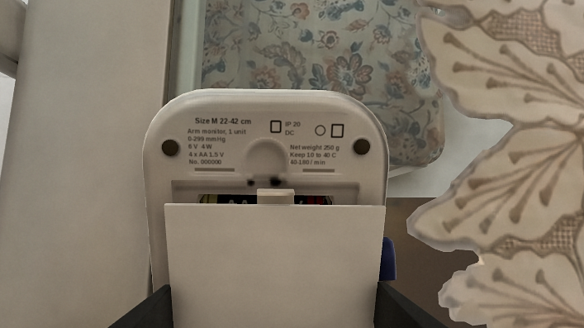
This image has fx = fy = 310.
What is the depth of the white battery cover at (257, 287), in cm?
10.7
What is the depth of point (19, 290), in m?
0.173
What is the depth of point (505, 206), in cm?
17.8
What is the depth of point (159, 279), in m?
0.128
